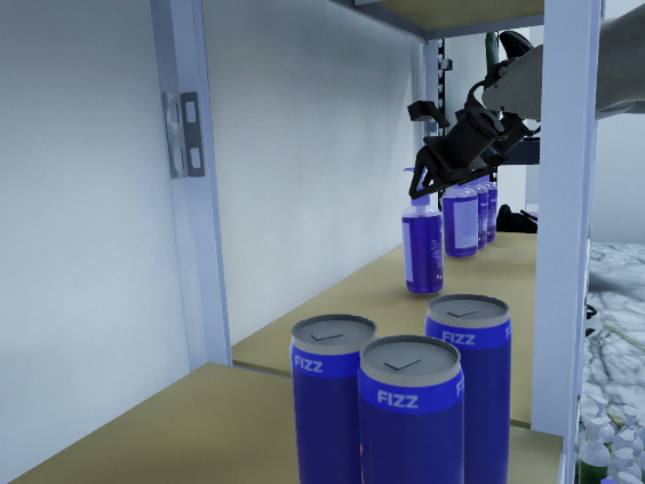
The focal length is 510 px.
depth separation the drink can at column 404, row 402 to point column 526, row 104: 36.8 centimetres.
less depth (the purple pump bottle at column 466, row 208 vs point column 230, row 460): Point column 230, row 460.
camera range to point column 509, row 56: 127.6 centimetres.
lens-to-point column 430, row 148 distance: 73.4 centimetres.
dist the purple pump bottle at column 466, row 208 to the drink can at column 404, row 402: 82.7 centimetres.
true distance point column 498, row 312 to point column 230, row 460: 25.3 centimetres.
